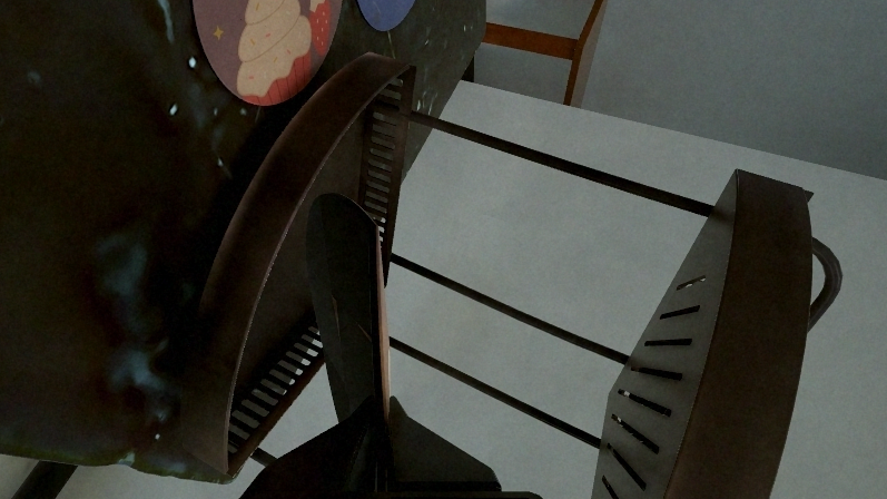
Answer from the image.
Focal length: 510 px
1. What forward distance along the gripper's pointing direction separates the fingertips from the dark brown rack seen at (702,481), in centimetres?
The dark brown rack seen at (702,481) lies ahead of the gripper tips, along the gripper axis, by 7 cm.
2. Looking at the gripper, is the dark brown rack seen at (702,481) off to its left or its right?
The dark brown rack seen at (702,481) lies to the gripper's right.
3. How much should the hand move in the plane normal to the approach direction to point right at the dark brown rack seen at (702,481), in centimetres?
To center the dark brown rack seen at (702,481) on the tool axis, the gripper moves 15 cm right and 4 cm down.
